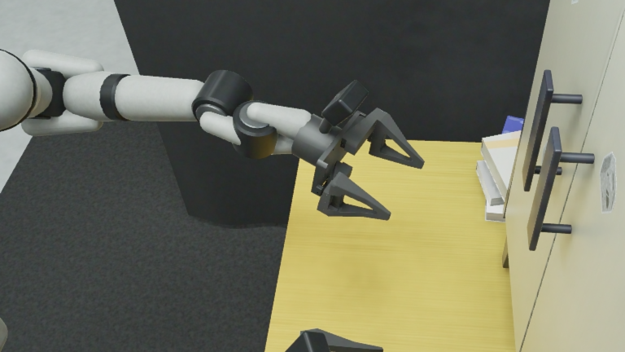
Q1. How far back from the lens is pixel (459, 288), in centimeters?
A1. 104

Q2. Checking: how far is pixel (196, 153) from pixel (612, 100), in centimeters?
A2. 145

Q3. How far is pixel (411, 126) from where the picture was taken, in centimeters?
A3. 168

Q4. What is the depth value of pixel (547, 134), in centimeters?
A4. 71

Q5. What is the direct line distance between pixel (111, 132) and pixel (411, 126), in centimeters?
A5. 121

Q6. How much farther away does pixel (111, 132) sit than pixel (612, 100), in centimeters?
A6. 194

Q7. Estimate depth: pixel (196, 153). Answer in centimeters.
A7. 183

